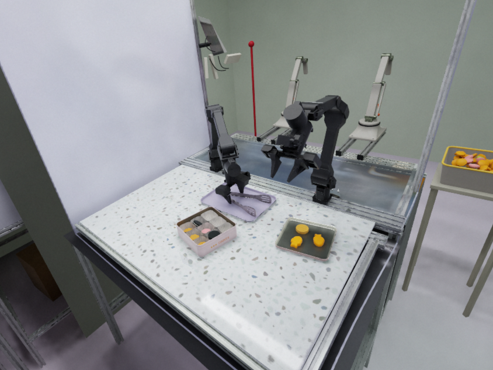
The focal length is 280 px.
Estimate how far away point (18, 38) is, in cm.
101.0
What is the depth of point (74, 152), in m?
1.252
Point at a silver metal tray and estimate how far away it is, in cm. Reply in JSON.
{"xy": [307, 244], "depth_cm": 98.8}
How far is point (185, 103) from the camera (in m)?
1.704
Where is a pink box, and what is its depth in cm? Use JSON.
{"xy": [200, 249], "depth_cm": 98.1}
